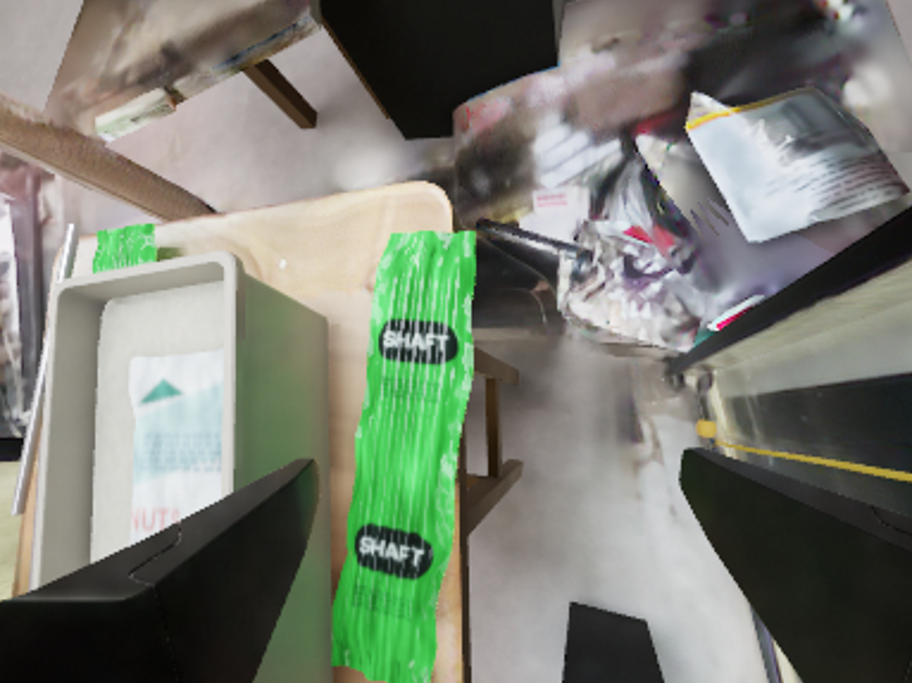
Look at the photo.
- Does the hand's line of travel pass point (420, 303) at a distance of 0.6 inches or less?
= No.
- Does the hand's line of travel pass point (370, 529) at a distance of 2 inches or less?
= No.
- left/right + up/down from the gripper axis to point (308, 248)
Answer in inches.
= left: 4.0 / up: 1.8
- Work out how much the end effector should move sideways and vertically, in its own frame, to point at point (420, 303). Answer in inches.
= left: 1.1 / up: 0.7
